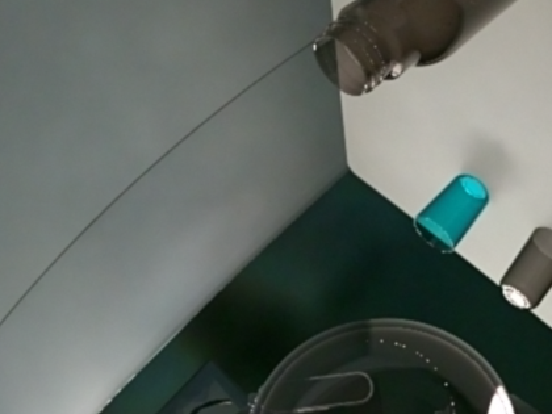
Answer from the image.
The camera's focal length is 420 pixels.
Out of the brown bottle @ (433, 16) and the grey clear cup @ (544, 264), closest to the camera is the brown bottle.
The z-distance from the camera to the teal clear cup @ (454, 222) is 51 cm.
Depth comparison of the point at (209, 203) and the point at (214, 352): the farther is the point at (214, 352).
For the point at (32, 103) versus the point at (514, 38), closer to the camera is the point at (514, 38).
